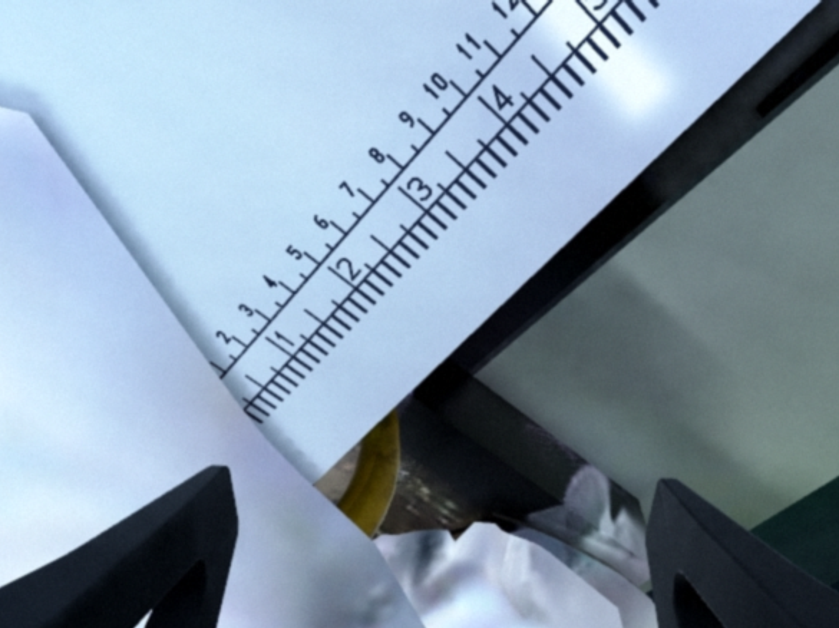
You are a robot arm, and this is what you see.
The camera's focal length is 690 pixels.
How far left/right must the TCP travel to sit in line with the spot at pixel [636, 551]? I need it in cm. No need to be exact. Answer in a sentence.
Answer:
Seen from the wrist camera, the spot at pixel [636, 551] is offset from the fingertips by 13 cm right.
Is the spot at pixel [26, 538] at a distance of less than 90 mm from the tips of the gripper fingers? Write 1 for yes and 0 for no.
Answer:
0
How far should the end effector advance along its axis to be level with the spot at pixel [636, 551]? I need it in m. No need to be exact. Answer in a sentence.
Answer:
To be level with the spot at pixel [636, 551], the gripper must still advance 0.28 m.
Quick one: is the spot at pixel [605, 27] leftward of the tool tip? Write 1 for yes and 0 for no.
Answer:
0
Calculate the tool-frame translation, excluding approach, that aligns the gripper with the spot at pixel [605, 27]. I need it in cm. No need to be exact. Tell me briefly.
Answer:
The gripper should go 3 cm right and 7 cm up.
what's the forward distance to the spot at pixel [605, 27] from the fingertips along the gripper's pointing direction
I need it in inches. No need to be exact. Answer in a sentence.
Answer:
The axial distance from the jaws to the spot at pixel [605, 27] is 2 in.
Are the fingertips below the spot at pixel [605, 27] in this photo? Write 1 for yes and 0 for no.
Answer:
1.
